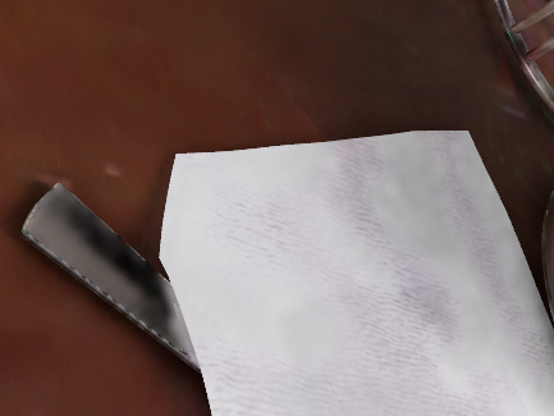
How far is point (308, 64) from me, looking through this camera?
(A) 326 mm (B) 923 mm (C) 548 mm (D) 193 mm
-> (A) 326 mm
Which one's further back, point (523, 106) or point (59, 158)?
(A) point (523, 106) (B) point (59, 158)
-> (A) point (523, 106)
I'm checking: point (206, 113) further than 100 mm from the camera?
(A) No (B) Yes
-> (B) Yes
